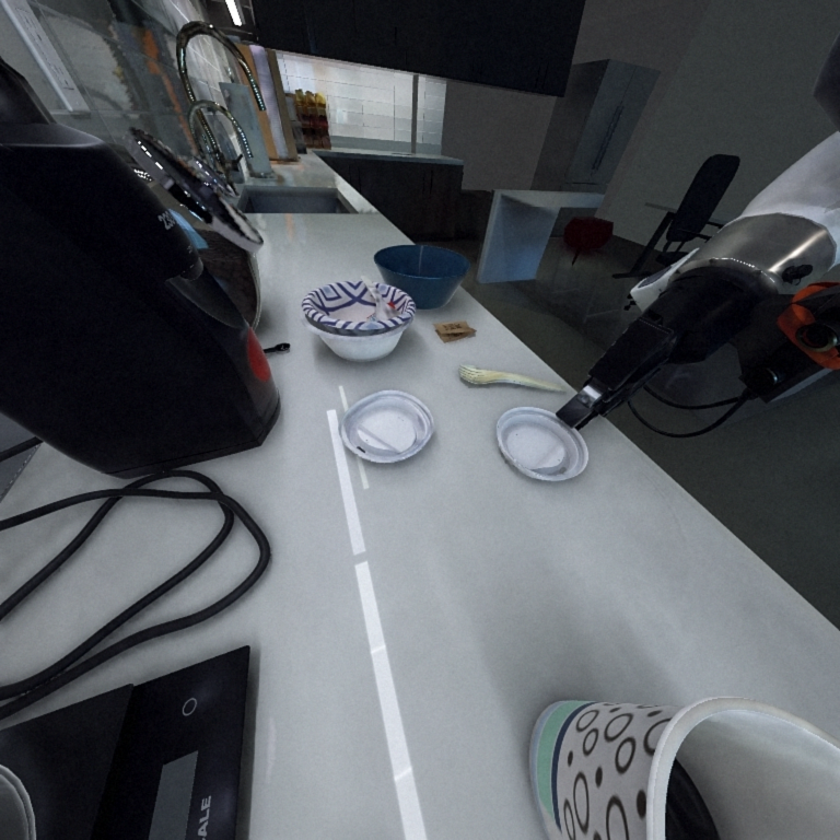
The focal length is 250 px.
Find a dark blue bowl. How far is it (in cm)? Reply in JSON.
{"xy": [436, 288], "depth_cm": 42.4}
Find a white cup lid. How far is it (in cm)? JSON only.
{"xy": [538, 443], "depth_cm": 28.1}
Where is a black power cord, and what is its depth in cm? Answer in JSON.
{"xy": [21, 518], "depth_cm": 17.1}
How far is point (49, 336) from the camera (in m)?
0.139
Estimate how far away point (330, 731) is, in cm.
14.0
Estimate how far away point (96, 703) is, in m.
0.123
